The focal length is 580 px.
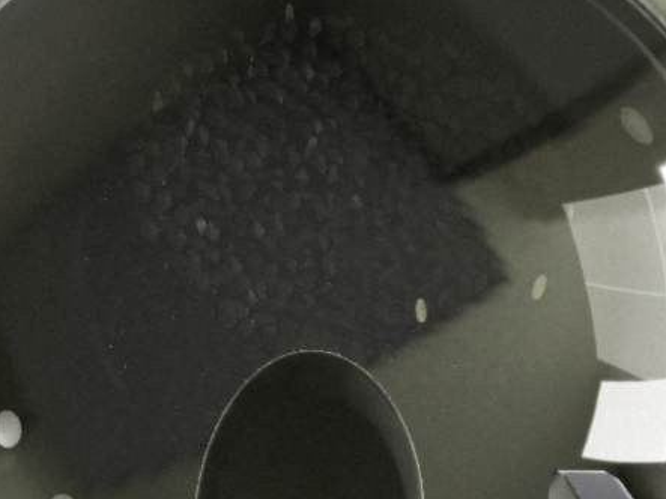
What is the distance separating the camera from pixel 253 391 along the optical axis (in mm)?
84

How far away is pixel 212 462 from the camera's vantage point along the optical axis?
0.086m

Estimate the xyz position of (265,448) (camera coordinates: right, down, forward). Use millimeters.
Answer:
(-10, 29, 85)

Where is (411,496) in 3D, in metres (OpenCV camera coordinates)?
(0.012, 0.038, 0.088)

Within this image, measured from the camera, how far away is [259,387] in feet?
0.276

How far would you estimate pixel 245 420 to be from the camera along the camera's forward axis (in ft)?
0.276

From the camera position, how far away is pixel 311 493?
0.287ft

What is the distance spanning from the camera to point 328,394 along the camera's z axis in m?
0.083

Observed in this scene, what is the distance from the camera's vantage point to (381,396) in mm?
86

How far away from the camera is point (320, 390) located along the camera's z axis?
0.083 metres

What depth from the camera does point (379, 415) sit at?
0.085 m

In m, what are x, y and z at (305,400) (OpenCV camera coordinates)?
(-0.004, 0.022, 0.084)
